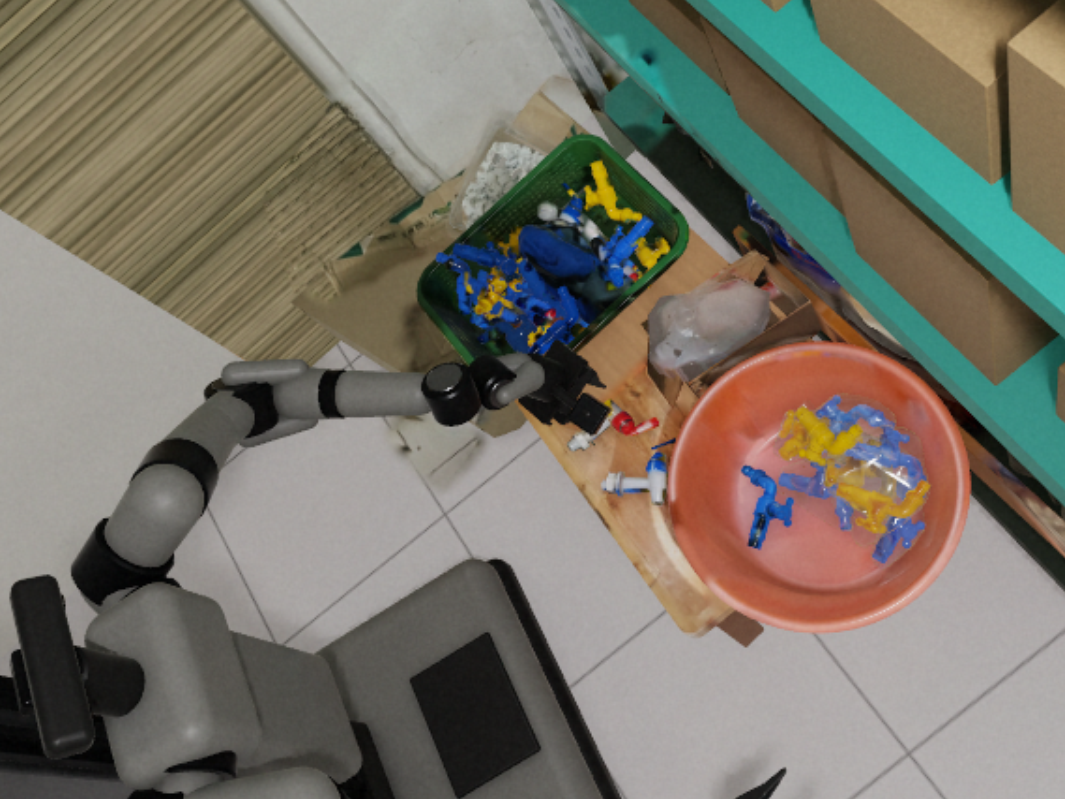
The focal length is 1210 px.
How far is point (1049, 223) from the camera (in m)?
0.84
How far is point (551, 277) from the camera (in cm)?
183.4
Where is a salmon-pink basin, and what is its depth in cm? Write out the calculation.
Position in the image: (745, 423)
Endpoints: (713, 592), (924, 381)
Apparent size = sqrt((924 - 713)**2 + (592 - 381)**2) = 298 px
Real size ~ 37.5 cm
Distance = focal length * real size / apparent size = 1210 * 37.5 / 298 = 152.3 cm
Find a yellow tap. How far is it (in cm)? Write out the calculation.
Position in the image: (824, 435)
Endpoints: (813, 463), (832, 421)
Apparent size = sqrt((832 - 813)**2 + (463 - 421)**2) = 46 px
Real size ~ 6.3 cm
Distance = focal length * real size / apparent size = 1210 * 6.3 / 46 = 165.7 cm
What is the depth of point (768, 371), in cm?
161.2
